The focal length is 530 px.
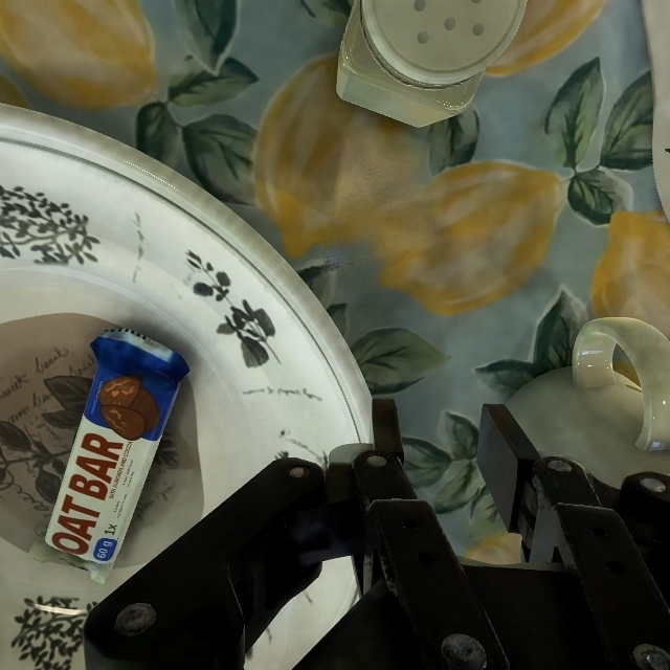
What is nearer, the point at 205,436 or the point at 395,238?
the point at 395,238

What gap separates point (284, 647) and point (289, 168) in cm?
23.0

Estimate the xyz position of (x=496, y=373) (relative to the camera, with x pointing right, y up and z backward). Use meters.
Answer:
(0.082, -0.019, -0.271)

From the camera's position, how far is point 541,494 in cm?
11.4

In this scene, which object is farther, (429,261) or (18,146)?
(429,261)

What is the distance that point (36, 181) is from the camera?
20.2 centimetres

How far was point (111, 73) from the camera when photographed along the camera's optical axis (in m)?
0.230

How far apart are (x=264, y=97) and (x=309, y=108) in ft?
0.063

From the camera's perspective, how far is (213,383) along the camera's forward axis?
262 millimetres

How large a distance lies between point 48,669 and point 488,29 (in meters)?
0.369

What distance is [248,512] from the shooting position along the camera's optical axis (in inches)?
4.06

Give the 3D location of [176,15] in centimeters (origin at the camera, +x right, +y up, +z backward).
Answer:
(-6.6, 13.4, -22.2)

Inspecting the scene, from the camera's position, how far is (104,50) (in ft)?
0.745

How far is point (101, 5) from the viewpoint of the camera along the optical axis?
0.222 meters

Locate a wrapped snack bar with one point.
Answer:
[130, 414]

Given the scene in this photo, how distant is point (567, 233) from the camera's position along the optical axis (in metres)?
0.242

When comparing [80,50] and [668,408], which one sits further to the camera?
[80,50]

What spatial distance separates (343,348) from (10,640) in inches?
10.74
